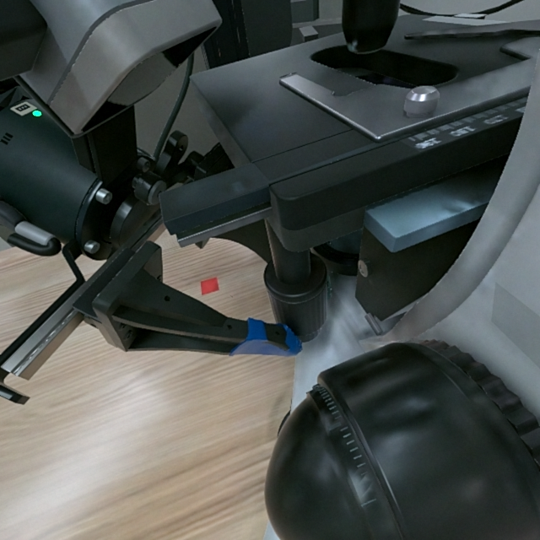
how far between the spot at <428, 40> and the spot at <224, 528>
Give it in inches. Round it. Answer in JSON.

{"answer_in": 11}

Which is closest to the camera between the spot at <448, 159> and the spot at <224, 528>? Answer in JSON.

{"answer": "spot at <448, 159>"}

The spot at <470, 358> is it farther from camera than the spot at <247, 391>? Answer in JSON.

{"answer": false}

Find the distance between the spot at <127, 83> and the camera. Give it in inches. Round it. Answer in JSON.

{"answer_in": 3}

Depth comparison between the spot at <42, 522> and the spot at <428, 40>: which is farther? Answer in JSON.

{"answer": "spot at <42, 522>"}

